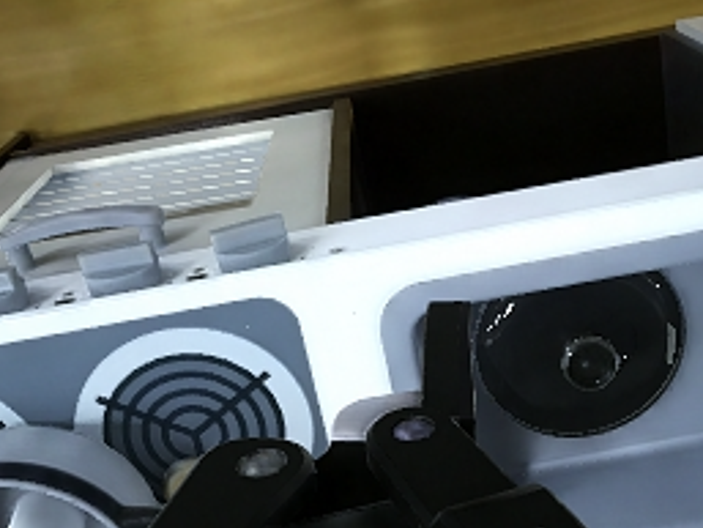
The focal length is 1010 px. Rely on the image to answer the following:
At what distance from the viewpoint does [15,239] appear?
60.2 cm

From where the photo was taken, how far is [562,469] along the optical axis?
0.601 meters

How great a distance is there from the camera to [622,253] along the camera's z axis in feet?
1.557

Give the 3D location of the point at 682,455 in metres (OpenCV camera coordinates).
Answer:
(0.199, 0.115, 0.588)

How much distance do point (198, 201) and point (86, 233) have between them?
8.7 cm

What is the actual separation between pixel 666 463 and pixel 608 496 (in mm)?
45

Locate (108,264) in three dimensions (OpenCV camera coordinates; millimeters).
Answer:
(-126, 0, 538)

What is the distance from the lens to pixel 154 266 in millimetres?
536

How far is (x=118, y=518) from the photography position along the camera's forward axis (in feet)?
1.525

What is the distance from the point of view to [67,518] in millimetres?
504

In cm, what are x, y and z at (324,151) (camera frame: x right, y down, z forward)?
(-2.0, -8.3, 75.7)

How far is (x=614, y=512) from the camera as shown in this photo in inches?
21.83

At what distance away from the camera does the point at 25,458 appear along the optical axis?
0.471m

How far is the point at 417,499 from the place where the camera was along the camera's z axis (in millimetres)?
106
